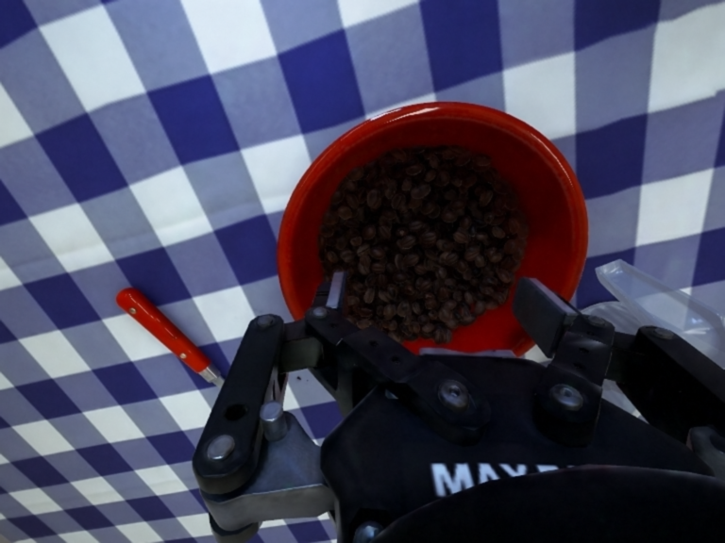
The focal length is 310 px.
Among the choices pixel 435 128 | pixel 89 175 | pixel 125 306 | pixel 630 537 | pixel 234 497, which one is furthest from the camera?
pixel 125 306

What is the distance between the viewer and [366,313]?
0.667 ft

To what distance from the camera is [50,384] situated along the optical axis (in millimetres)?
278

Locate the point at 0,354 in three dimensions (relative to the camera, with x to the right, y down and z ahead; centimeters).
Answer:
(-31.2, 7.2, 26.6)

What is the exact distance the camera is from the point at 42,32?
17.1 centimetres

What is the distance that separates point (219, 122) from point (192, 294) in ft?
0.42

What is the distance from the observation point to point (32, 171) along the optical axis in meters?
0.20

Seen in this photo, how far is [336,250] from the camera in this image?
0.20 metres

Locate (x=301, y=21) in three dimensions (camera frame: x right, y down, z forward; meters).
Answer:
(-0.033, -0.135, 0.166)

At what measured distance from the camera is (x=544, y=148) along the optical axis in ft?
0.46

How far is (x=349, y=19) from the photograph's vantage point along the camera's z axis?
0.17m

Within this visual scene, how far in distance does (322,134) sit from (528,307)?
0.494 feet

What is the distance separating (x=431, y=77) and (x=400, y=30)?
0.03 metres

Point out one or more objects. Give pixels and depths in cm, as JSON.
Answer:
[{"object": "red bowl", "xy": [558, 250], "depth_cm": 16.9}]

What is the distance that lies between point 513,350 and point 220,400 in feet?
0.55

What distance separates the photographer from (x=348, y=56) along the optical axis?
6.79 inches

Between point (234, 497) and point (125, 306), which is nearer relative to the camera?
point (234, 497)

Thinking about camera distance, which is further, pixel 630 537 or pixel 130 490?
pixel 130 490
